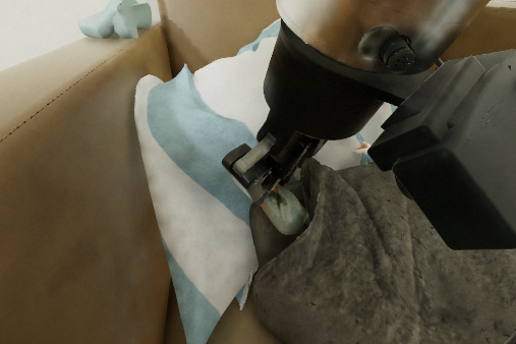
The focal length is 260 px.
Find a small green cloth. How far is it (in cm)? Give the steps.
Pixel: (277, 202)
Opposite edges: (271, 221), (298, 199)
Apparent size = sqrt((298 - 271)**2 + (221 - 199)**2) = 35 px
Actual size ~ 3.6 cm
Distance from the camera = focal length * actual size / apparent size = 260 * 3.6 / 35 = 26.7 cm
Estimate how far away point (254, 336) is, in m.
0.254
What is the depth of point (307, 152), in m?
0.225
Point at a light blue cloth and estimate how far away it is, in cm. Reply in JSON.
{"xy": [126, 22], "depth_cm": 31.4}
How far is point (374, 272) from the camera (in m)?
0.227
